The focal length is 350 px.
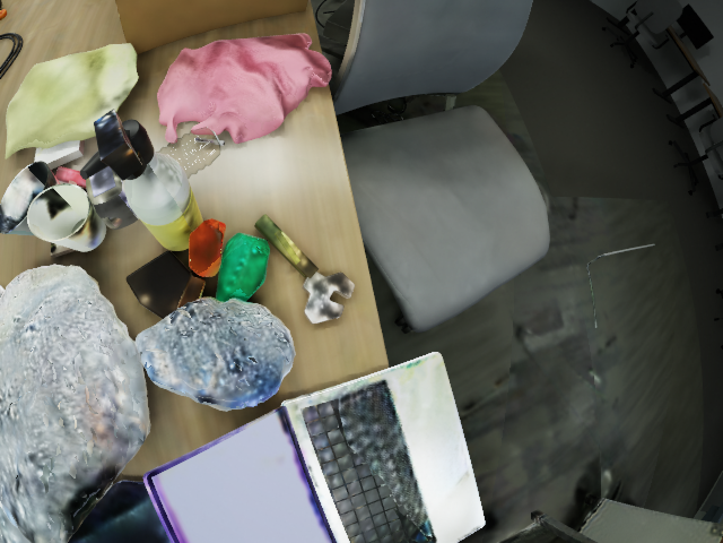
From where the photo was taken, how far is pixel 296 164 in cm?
47.8

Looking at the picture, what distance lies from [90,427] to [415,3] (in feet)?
2.323

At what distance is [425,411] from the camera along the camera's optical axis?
437 mm

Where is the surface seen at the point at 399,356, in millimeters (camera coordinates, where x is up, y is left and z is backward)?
(-303, -134, -1209)

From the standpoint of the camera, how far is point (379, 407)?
42.0 cm

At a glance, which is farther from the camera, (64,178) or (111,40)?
(111,40)

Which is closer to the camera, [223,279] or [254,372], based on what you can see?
[254,372]

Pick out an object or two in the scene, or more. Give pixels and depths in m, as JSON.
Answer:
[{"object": "yellow-green sheet", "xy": [63, 103], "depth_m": 0.341}, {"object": "pink cloth", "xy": [238, 79], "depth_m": 0.438}, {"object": "wrench", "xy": [313, 307], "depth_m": 0.427}, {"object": "dark angular block", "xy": [175, 287], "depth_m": 0.365}]

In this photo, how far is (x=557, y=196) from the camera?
5.452 ft

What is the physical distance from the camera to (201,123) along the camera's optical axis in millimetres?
418

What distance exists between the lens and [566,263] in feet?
5.145

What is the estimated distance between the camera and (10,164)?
0.339 metres

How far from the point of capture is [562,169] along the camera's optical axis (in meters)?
1.736

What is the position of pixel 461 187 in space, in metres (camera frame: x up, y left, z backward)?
(0.194, -0.230, -0.767)

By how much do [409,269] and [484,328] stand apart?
0.824 m

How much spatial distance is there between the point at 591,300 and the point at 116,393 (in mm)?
1961

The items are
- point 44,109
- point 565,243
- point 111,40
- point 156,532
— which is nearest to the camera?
point 156,532

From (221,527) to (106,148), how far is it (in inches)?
12.12
